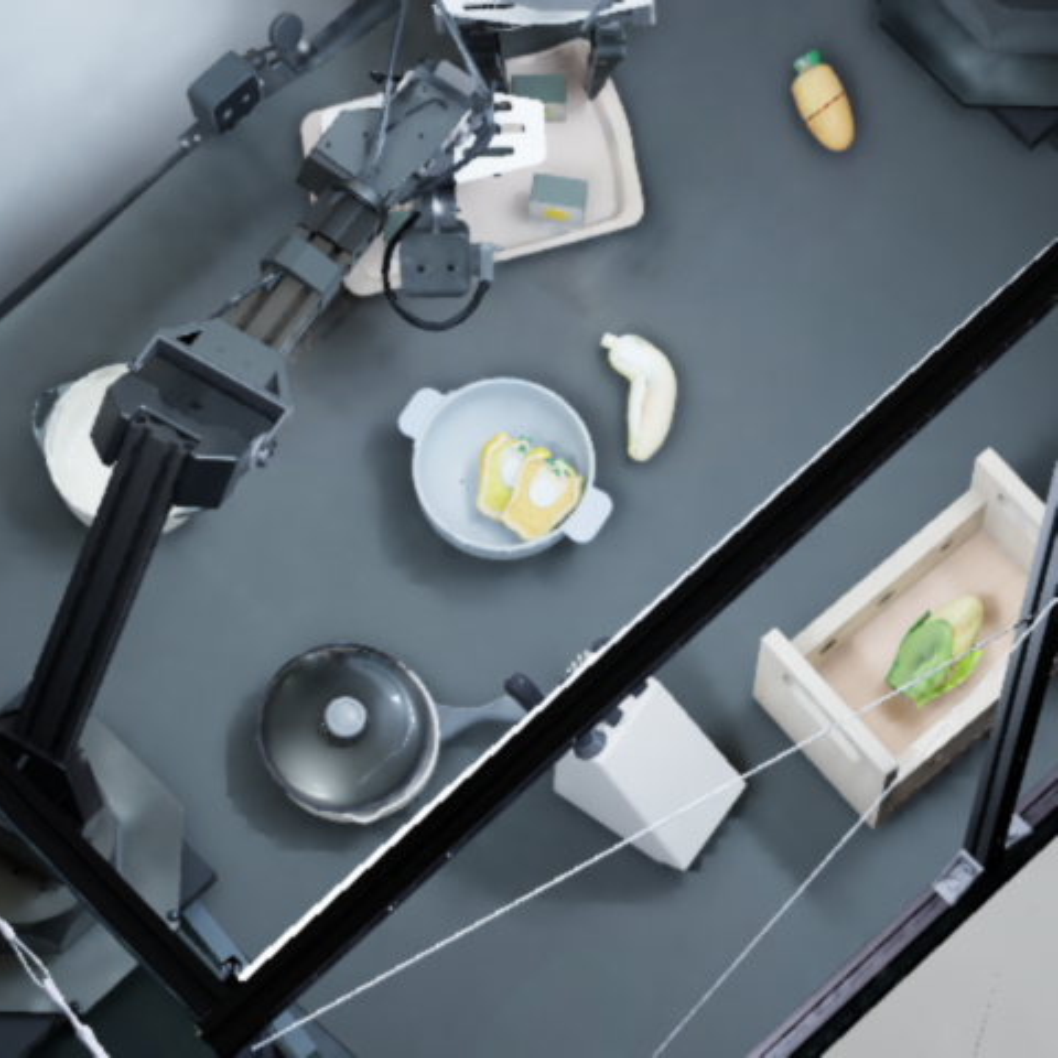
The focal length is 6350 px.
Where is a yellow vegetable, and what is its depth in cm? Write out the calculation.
Pixel: (530, 508)
Edges: (506, 524), (566, 465)
Apparent size = sqrt((566 - 506)**2 + (524 - 465)**2) = 84 px
Physical size ~ 5.8 cm
Depth = focal length * physical size / apparent size = 6350 * 5.8 / 84 = 438.5 cm
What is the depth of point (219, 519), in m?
4.334
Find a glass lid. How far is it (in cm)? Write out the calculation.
Pixel: (358, 699)
Edges: (282, 666), (404, 788)
Apparent size = sqrt((404 - 282)**2 + (788 - 666)**2) = 173 px
Physical size ~ 11.6 cm
Depth = focal length * physical size / apparent size = 6350 * 11.6 / 173 = 425.8 cm
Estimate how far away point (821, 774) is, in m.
4.257
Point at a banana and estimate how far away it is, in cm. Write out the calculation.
Pixel: (657, 406)
Edges: (632, 335), (659, 444)
Apparent size = sqrt((659 - 632)**2 + (444 - 335)**2) = 112 px
Physical size ~ 7.9 cm
Depth = focal length * physical size / apparent size = 6350 * 7.9 / 112 = 447.9 cm
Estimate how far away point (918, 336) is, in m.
4.349
